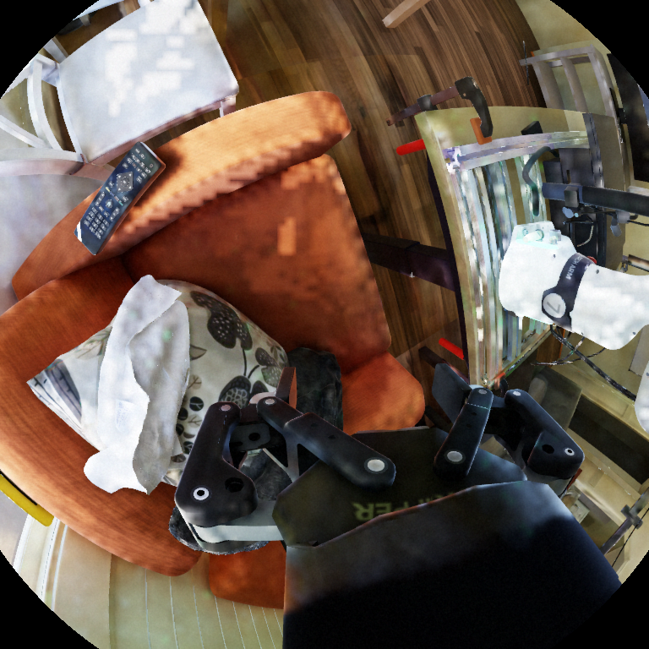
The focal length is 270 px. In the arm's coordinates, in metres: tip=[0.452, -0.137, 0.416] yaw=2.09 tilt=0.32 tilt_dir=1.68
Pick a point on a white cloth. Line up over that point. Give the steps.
White cloth: pixel (135, 396)
Going straight down, the gripper lands at: (270, 262)
Offset right in the image ≈ -0.201 m
Offset up in the image ≈ -0.068 m
Image right, in the arm's axes = (cos(yaw), sin(yaw)) = (cos(2.09), sin(2.09)) = (-0.496, 0.868)
Image up, in the arm's axes = (-sin(yaw), cos(yaw)) = (-0.868, -0.496)
Move = offset right × image right + offset up × image up = -0.201 × (-0.496, 0.868) + (-0.068) × (-0.868, -0.496) = (0.159, -0.141) m
Goal = tip + move = (0.452, -0.137) + (0.159, -0.141) = (0.611, -0.278) m
Distance to move = √(0.159² + (-0.141)²) = 0.213 m
Lined up to begin with (within 0.02 m)? 0.213 ≥ 0.02, so no
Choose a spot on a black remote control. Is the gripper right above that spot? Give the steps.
Black remote control: pixel (121, 181)
Going straight down, the gripper lands at: (270, 262)
Offset right in the image ≈ -0.225 m
Offset up in the image ≈ 0.168 m
Image right, in the arm's axes = (cos(yaw), sin(yaw)) = (cos(2.09), sin(2.09)) = (-0.496, 0.868)
Image up, in the arm's axes = (-sin(yaw), cos(yaw)) = (-0.868, -0.496)
Move = offset right × image right + offset up × image up = -0.225 × (-0.496, 0.868) + 0.168 × (-0.868, -0.496) = (-0.034, -0.279) m
Goal = tip + move = (0.452, -0.137) + (-0.034, -0.279) = (0.418, -0.416) m
Distance to move = √((-0.034)² + (-0.279)²) = 0.281 m
Lined up (within 0.02 m)? 0.281 ≥ 0.02, so no
